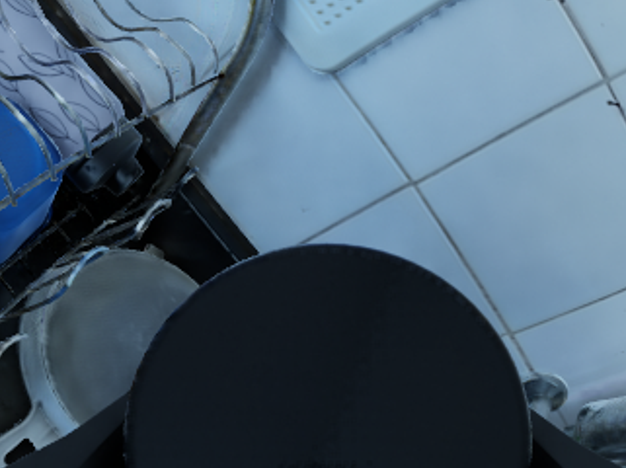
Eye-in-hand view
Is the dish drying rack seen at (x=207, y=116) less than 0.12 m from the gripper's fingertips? No.
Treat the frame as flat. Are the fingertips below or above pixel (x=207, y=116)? Below.
